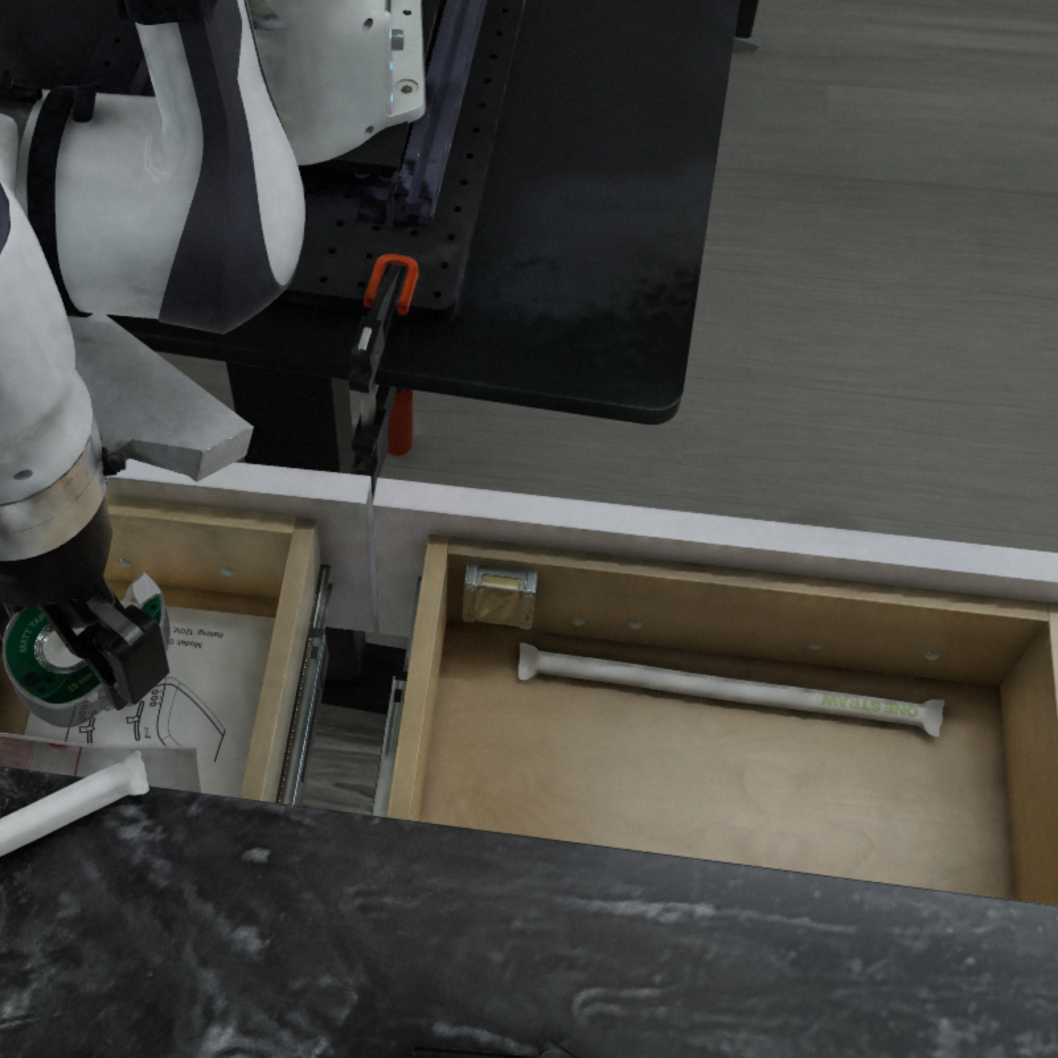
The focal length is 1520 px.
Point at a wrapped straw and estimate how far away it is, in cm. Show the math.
Pixel: (708, 688)
Edges: (519, 661), (942, 718)
Apparent size = √((942 - 519)² + (718 - 661)²) = 427 px
Actual size ≈ 24.1 cm
Depth = focal length × actual size / apparent size = 1520 × 24.1 / 427 = 85.8 cm
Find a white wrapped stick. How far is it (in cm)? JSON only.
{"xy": [25, 824], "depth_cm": 69.1}
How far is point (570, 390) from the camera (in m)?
0.956
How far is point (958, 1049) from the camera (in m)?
0.632
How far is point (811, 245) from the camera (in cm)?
197.9
